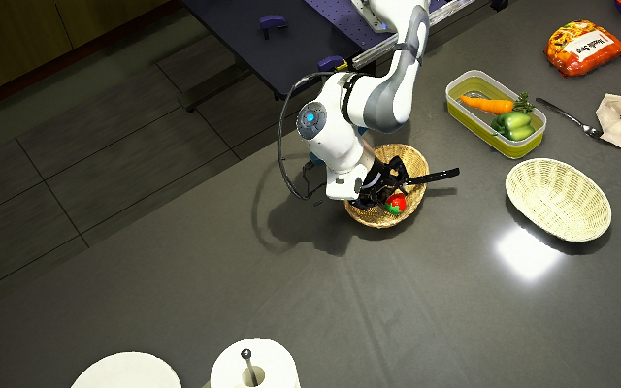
What distance separates the orange noodle packet at (585, 52) from the camera?
A. 15.9ft
B. 1.5ft
C. 7.3ft
D. 3.3ft
C
Along the viewing direction, how far away is the black spoon at (412, 180)?
A. 3.2ft
B. 13.8ft
C. 6.6ft
D. 28.8ft
C
Between the red strawberry at (397, 203) and the spot at (498, 33), what's closest to the camera?
A. the red strawberry at (397, 203)
B. the spot at (498, 33)
A
Looking at this photo, what's the depth of the spot at (179, 335)?
A. 13.0ft
B. 6.2ft
C. 3.0ft
D. 1.4ft
B
What's the range from the camera to the silver utensil at (589, 131)?
A. 6.9ft
B. 3.7ft
A
